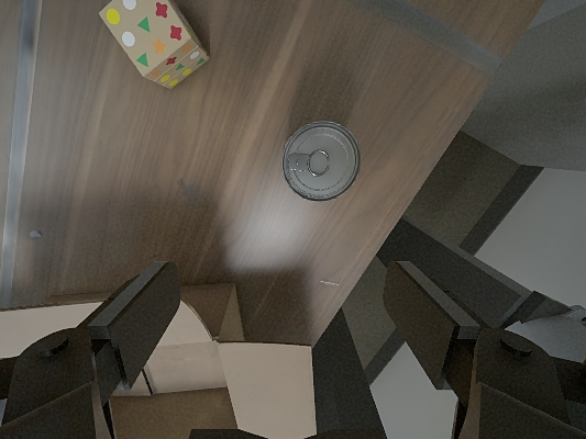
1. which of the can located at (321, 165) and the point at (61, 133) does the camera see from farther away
The more distant is the point at (61, 133).
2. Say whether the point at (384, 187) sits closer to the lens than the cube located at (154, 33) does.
No.
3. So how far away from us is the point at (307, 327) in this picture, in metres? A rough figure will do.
Close to 0.38 metres.
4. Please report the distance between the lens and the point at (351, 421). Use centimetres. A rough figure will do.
Roughly 62 centimetres.
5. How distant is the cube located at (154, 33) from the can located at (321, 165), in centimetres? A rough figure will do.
I'd say 19 centimetres.
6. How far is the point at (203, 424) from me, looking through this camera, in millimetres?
It's about 356 millimetres away.
